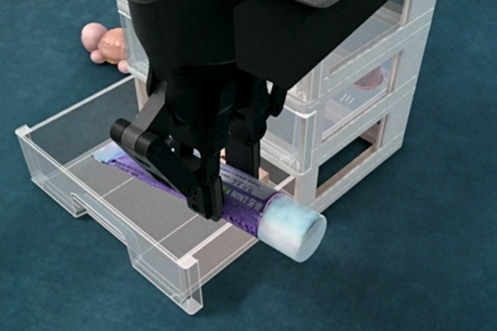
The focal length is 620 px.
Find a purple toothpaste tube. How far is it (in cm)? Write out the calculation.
Location: (251, 200)
Opposite edges: (228, 222), (252, 177)
Apparent span = √((252 - 228)² + (222 - 177)²) = 51 px
Physical span ≈ 3.2 cm
Distance from the camera = focal length × physical span / apparent span = 620 × 3.2 / 51 = 38.9 cm
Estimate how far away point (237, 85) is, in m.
0.330
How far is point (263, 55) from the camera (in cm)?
23.0
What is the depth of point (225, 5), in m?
0.257
